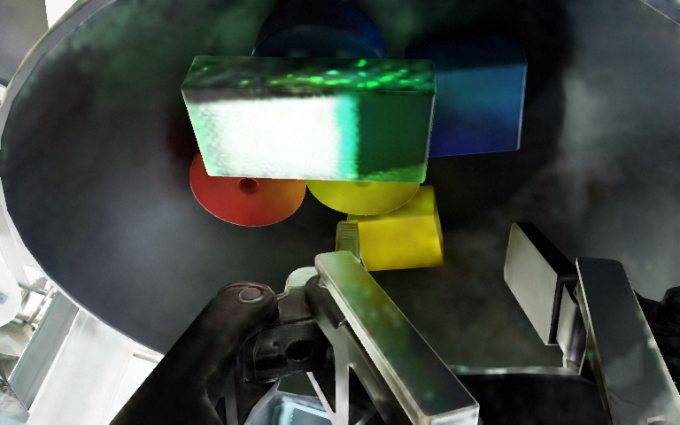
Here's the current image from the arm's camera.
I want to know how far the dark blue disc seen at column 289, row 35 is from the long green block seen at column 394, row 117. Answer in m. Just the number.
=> 0.03
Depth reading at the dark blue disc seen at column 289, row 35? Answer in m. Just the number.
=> 0.12
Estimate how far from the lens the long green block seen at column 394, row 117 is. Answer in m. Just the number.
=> 0.12
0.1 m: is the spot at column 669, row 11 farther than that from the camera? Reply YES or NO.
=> NO
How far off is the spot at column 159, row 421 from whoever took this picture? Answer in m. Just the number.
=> 0.08
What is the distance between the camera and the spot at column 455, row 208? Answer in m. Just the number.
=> 0.19
